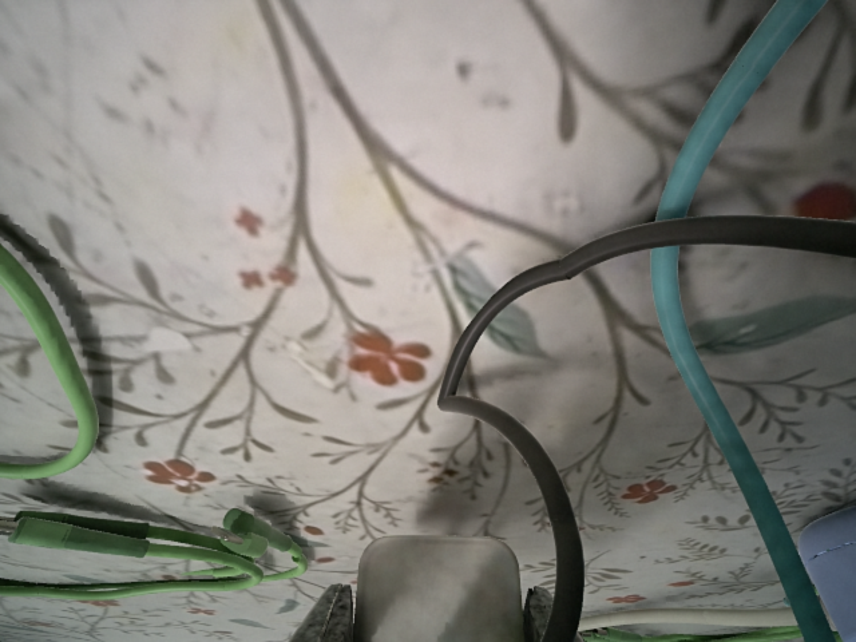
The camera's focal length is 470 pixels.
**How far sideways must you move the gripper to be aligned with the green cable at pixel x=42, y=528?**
left 10.3 centimetres

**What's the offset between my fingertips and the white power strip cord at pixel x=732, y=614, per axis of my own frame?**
right 11.9 centimetres; down 9.2 centimetres; forward 6.9 centimetres

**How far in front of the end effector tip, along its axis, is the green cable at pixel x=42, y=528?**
~2.7 centimetres

